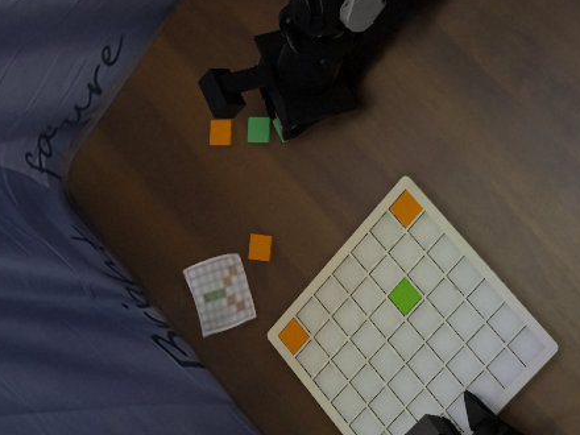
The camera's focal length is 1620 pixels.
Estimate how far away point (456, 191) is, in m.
1.527
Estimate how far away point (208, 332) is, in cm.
168.0
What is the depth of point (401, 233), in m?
1.552
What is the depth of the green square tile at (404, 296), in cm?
168.5
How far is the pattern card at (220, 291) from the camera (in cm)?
168.6
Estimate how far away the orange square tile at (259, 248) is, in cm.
162.0
